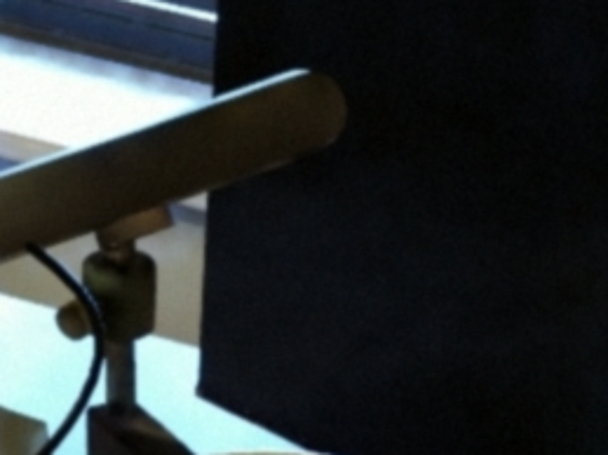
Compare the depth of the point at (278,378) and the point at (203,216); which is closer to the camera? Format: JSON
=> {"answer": "point at (278,378)"}
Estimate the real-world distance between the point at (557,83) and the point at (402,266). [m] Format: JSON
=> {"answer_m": 0.15}
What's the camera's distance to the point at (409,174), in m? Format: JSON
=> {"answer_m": 2.81}
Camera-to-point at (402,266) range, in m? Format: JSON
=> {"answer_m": 2.83}
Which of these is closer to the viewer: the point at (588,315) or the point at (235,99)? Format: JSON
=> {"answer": "point at (235,99)"}
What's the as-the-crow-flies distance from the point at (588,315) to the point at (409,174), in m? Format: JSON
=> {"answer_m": 0.13}
